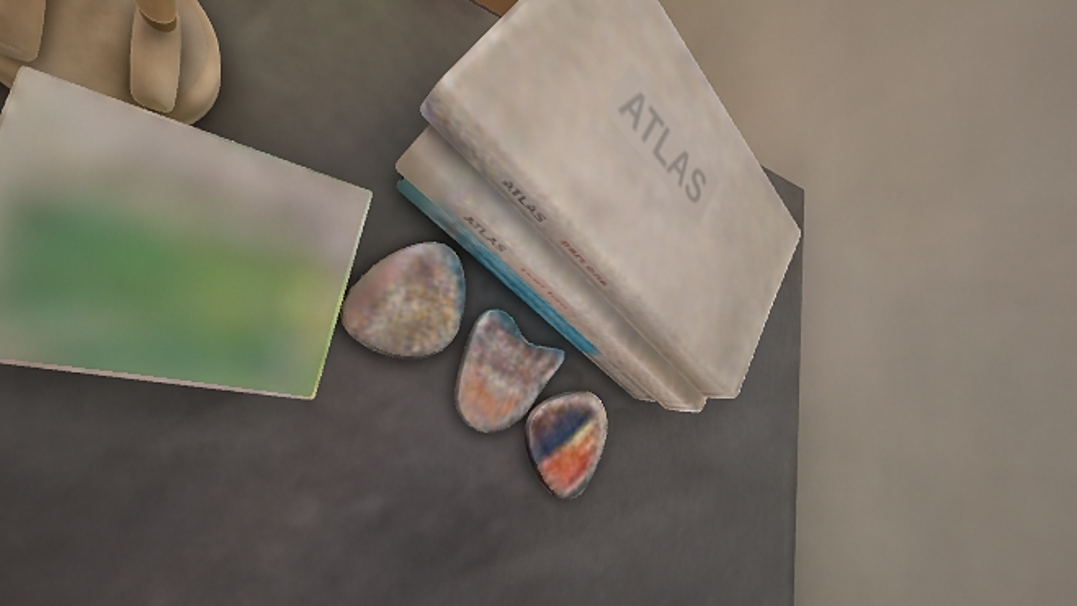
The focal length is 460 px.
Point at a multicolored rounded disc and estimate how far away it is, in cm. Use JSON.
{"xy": [566, 463], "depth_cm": 29.1}
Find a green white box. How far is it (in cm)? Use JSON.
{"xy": [138, 193], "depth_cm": 12.8}
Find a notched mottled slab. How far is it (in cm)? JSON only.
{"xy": [507, 391], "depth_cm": 26.8}
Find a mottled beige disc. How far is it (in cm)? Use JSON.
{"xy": [430, 275], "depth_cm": 24.3}
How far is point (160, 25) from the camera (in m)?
0.162
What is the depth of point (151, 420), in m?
0.180
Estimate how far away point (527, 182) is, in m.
0.199
